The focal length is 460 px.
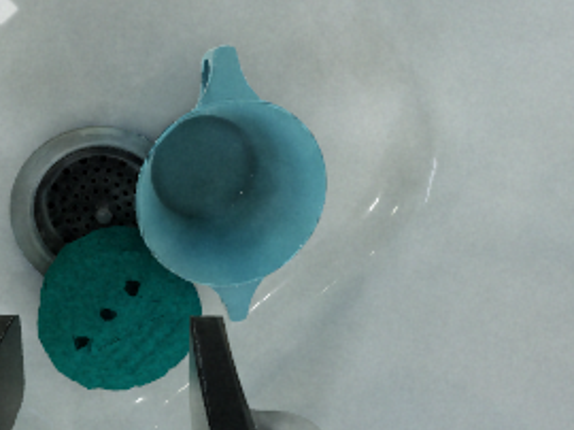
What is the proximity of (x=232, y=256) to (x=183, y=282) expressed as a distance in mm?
33

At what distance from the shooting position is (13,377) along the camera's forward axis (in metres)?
0.085

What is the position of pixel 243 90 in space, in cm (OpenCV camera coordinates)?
(-2.4, -5.6, 21.1)

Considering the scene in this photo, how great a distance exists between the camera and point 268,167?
27.8cm

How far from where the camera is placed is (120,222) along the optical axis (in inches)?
11.53

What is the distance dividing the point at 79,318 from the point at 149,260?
0.170 feet

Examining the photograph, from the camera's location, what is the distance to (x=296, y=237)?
0.842 feet

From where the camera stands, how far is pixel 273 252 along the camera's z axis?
10.18 inches

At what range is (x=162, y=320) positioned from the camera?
26.3 centimetres

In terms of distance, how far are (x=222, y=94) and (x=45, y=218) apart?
145mm

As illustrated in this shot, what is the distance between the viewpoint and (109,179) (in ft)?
0.920

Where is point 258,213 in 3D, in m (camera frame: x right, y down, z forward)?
(-0.023, 0.001, 0.279)

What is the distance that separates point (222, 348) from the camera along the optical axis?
88mm
